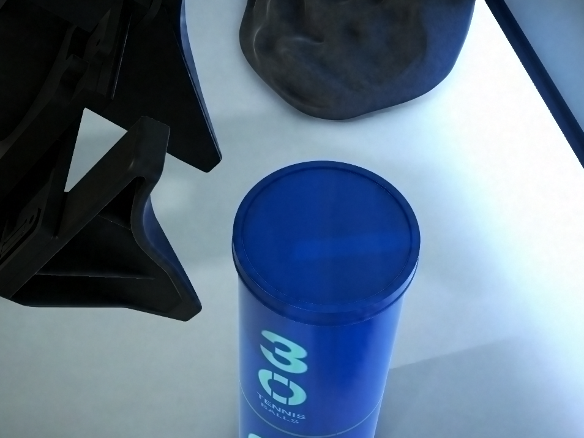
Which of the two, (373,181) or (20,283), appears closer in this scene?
(20,283)

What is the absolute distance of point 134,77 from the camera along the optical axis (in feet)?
1.468

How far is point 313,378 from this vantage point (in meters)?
0.480

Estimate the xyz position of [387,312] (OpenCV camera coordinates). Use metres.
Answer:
(0.040, 0.039, 0.457)

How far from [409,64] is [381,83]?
2.5cm

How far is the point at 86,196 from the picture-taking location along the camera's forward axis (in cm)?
35.5

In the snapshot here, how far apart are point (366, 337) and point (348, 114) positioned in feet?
1.097

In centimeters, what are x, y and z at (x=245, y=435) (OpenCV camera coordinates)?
(-2.4, 11.2, 57.2)

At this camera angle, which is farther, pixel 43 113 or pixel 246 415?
pixel 246 415

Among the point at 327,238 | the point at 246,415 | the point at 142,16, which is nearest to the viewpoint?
the point at 142,16

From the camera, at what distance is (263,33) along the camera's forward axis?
31.11 inches

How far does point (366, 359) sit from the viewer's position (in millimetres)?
479

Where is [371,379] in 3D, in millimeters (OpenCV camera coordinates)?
(36, 73, 501)

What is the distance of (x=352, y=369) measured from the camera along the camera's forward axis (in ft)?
1.572

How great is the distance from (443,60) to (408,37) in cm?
3.1

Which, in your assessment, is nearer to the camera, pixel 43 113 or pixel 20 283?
pixel 43 113

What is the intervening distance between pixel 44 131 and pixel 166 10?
0.278 feet

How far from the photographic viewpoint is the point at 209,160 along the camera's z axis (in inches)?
19.01

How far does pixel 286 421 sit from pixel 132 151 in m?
0.223

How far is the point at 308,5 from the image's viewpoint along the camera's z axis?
792mm

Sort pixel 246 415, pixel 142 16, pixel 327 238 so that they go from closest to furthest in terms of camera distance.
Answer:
pixel 142 16 → pixel 327 238 → pixel 246 415

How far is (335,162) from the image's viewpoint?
0.479m

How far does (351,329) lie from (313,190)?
6.3 cm
